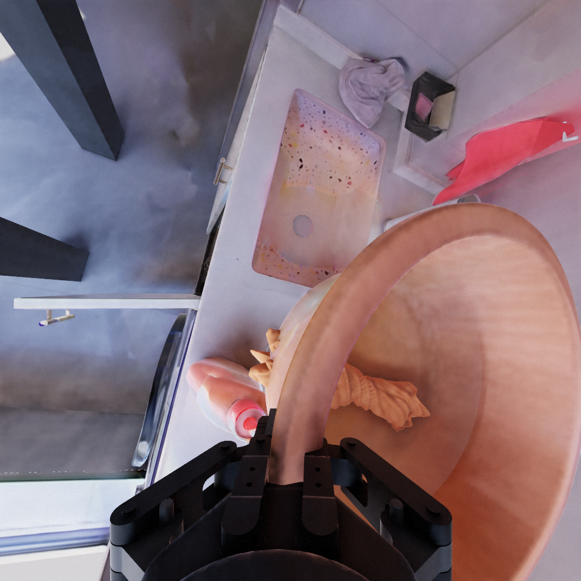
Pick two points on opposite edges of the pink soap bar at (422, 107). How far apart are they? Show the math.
Actual size ~ 5.3 cm
Opposite edges: (419, 117), (426, 96)
Apparent size = sqrt((426 - 419)**2 + (117 - 96)**2) = 22 px
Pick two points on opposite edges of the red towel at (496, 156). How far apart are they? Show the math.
Actual size ~ 10.0 cm
Opposite edges: (482, 132), (505, 172)
Apparent size = sqrt((505 - 482)**2 + (172 - 132)**2) = 46 px
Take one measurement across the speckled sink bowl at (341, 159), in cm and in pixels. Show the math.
Actual size ~ 47.8 cm
Opposite edges: (301, 285), (343, 113)
Apparent size = sqrt((343 - 301)**2 + (285 - 113)**2) = 177 px
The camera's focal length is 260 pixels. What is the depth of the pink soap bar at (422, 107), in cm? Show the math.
Depth = focal length * actual size / apparent size = 260 * 5.3 / 22 = 62.6 cm
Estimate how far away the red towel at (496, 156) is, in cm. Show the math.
Depth = focal length * actual size / apparent size = 260 * 10.0 / 46 = 56.5 cm
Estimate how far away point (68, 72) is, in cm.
75.0
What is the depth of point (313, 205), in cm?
78.8
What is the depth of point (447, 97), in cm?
62.6
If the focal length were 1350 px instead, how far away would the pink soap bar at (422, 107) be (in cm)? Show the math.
Depth = focal length * actual size / apparent size = 1350 * 5.3 / 22 = 325.2 cm
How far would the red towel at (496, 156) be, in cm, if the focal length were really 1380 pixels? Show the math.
Depth = focal length * actual size / apparent size = 1380 * 10.0 / 46 = 300.0 cm
